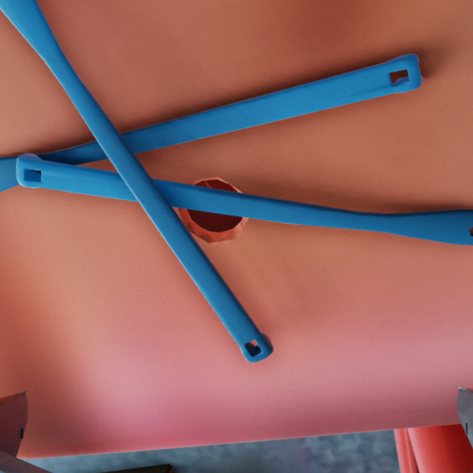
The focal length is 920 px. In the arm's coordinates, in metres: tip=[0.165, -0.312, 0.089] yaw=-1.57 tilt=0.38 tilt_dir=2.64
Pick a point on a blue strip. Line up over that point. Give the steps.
Blue strip: pixel (26, 18)
Going straight down, the gripper lands at: (264, 284)
Offset right in the picture ~ -0.062 m
Offset up in the picture ~ 0.080 m
Picture right, in the arm's axes = (cos(yaw), sin(yaw)) = (cos(-1.57), sin(-1.57)) = (0.001, -1.000)
Picture up, in the arm's axes = (-sin(yaw), cos(yaw)) = (1.000, 0.001)
Move = offset right * picture right + offset up * picture up = -0.062 * (0.001, -1.000) + 0.080 * (1.000, 0.001) = (0.080, 0.062) m
Target = tip + move = (0.165, -0.312) + (0.080, 0.062) = (0.245, -0.250) m
Distance to move = sqrt(0.080**2 + 0.062**2) = 0.101 m
Lined up before the move (within 0.02 m)? 0.101 >= 0.02, so no
